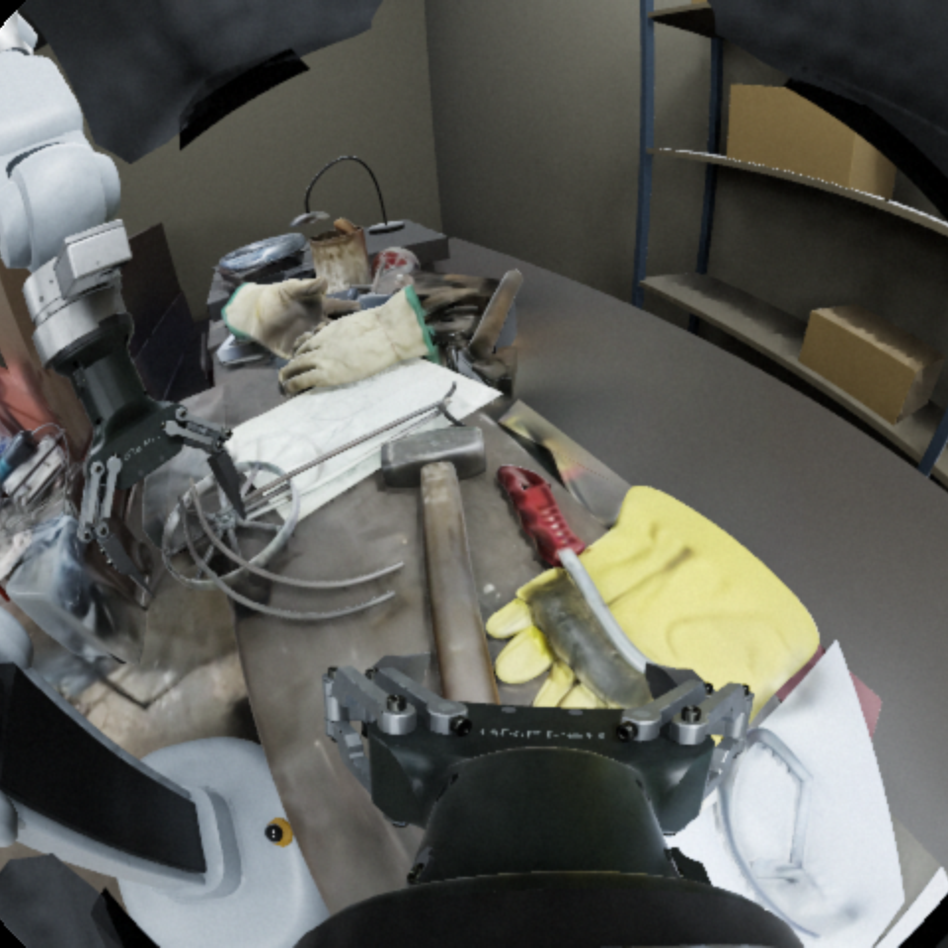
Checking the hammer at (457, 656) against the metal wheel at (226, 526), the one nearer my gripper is the hammer.
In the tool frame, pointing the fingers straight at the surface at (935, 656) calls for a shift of 39.4 cm right and 8.0 cm down.
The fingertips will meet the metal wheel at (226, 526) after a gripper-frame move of 29.6 cm left, 5.5 cm up and 15.8 cm forward.
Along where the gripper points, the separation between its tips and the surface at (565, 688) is 6.8 cm.
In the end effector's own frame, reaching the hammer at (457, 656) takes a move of 5.1 cm left, 2.2 cm down and 6.8 cm forward.
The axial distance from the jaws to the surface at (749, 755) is 3.1 cm.
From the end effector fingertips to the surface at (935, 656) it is 41.5 cm.
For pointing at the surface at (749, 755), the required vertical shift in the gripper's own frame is down.
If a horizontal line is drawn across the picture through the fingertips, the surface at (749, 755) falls below it.
